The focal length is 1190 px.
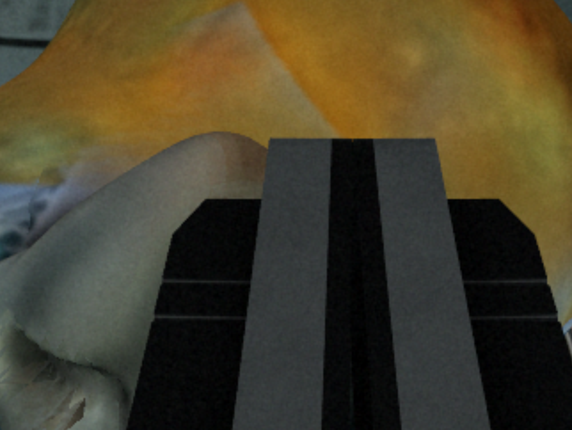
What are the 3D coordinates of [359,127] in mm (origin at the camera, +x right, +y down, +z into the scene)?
(9, -11, 143)

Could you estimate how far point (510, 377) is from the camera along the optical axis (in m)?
0.08

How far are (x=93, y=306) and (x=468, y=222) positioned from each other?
3.0 cm

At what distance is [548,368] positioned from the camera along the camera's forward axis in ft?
0.26

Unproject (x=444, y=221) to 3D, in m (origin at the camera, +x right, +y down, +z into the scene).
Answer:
(0.011, 0.000, 0.085)

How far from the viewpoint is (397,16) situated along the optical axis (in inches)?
5.78

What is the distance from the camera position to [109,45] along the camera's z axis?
0.498 feet

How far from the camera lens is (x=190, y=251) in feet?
0.29

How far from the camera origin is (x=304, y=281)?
7.9 centimetres

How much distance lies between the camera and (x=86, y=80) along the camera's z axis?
0.475 ft

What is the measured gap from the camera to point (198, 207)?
9.4cm

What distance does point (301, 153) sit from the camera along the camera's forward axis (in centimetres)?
9.3

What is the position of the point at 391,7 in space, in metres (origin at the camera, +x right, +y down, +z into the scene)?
(0.013, -0.026, 0.147)
